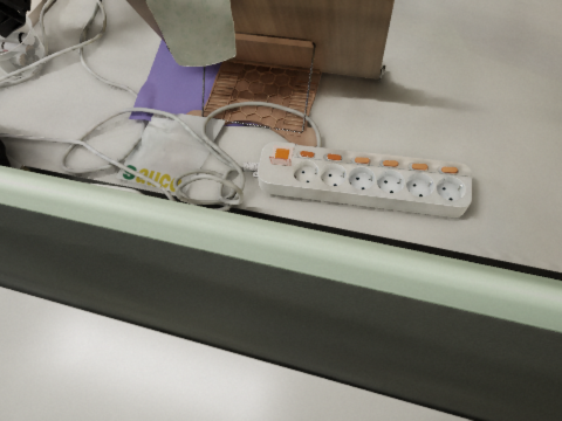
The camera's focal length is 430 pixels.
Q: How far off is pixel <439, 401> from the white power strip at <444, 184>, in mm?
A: 307
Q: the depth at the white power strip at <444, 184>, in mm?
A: 657
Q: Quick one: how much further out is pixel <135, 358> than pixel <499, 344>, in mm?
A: 353
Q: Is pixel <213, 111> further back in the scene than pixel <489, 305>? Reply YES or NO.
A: YES.
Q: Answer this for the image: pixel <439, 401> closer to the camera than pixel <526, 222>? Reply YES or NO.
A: YES.
